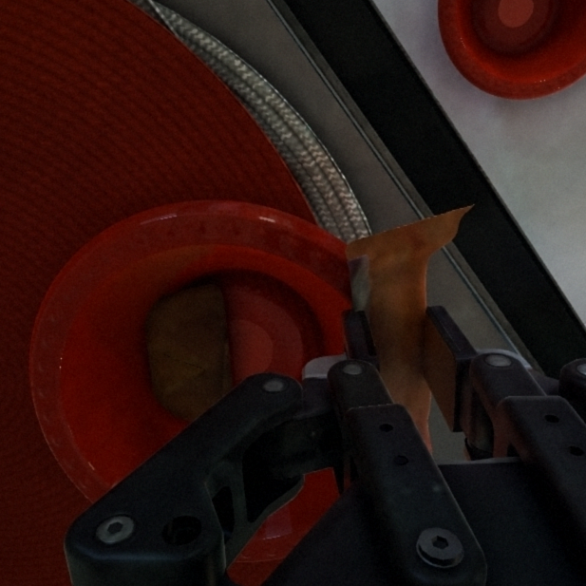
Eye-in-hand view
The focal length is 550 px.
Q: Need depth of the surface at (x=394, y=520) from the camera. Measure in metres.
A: 0.077 m.
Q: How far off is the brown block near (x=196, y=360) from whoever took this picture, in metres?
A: 0.242 m.
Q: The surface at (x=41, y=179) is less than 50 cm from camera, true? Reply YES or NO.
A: YES.
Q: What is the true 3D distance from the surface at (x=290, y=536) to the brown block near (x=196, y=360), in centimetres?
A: 8.2 cm.
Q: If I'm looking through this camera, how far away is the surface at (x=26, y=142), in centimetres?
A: 22.3 cm.
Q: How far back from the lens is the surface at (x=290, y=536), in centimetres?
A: 22.1 cm.
